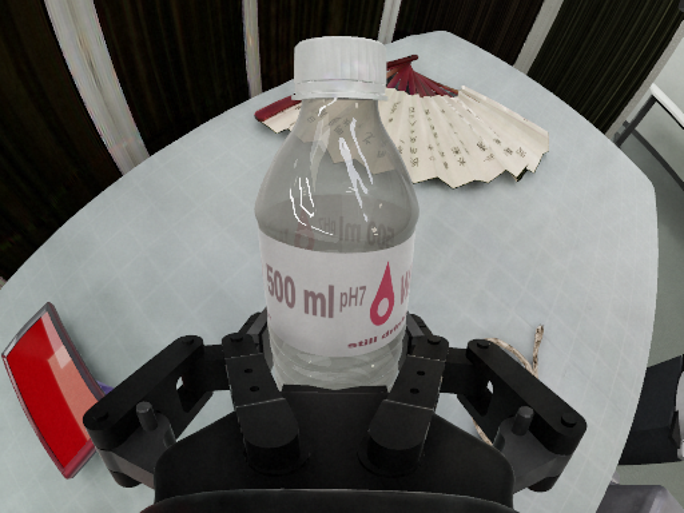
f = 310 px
In this image, the curled beige rope at x=519, y=354 is behind point x=317, y=425 by roughly 20 cm.
When point x=322, y=401 and point x=617, y=262 are compared by camera distance, the farther is point x=617, y=262.
Between the cream folding fan at x=434, y=124 and the curled beige rope at x=519, y=354, the distance is 33 cm.
Given the cream folding fan at x=434, y=124 and point x=128, y=286, the farther one from the lens is the cream folding fan at x=434, y=124.
In this photo, of point x=466, y=134 and point x=24, y=307, the more distant one is point x=466, y=134.
Taking depth into account, point x=617, y=262 and point x=295, y=429 are 53 cm apart.
The photo places point x=295, y=429 at a depth of 6 cm.
